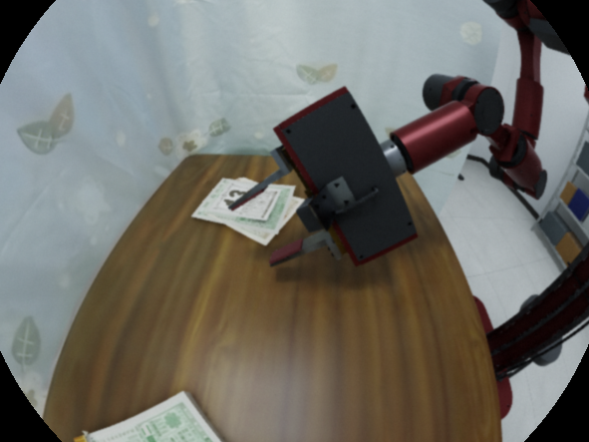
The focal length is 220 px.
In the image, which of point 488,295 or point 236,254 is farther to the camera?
point 488,295

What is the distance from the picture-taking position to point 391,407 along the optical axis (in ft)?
0.525

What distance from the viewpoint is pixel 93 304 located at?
0.700 feet

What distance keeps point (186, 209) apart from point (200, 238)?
0.088 metres

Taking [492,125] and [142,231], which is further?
[142,231]

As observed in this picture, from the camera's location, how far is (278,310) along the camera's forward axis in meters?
0.249

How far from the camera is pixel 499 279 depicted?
1.079 meters

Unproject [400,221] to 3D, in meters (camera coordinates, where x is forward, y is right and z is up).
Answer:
(0.198, 0.102, -0.001)

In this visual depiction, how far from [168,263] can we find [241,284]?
0.118 metres

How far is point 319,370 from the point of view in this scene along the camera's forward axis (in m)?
0.197

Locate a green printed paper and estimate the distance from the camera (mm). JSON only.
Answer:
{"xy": [284, 195], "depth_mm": 408}

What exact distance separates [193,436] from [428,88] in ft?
1.527

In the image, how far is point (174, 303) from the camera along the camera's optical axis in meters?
0.242

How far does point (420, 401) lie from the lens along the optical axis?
159 mm

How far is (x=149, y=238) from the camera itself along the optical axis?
0.317m

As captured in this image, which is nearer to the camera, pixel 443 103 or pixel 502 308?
pixel 443 103

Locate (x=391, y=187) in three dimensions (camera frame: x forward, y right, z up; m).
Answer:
(0.186, 0.087, 0.030)

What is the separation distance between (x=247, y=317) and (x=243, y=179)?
0.953 ft
